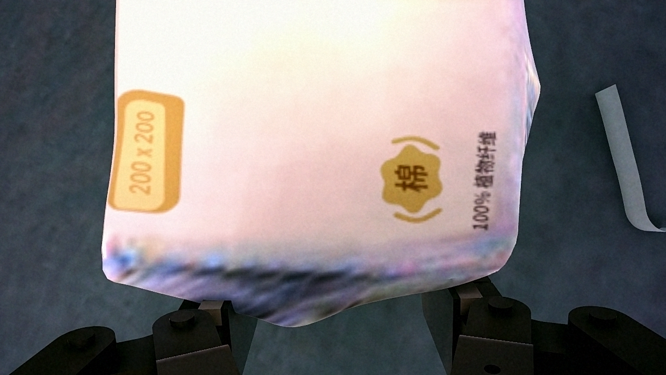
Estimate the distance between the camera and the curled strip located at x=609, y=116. 24.4 centimeters.
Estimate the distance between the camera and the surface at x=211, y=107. 12.3 centimeters.
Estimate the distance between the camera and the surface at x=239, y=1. 12.6 centimeters.
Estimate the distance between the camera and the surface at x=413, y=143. 12.2 centimeters.
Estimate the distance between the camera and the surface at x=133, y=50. 12.5 centimeters.
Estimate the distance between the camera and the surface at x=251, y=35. 12.5 centimeters.
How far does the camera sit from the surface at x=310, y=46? 12.5 centimeters.
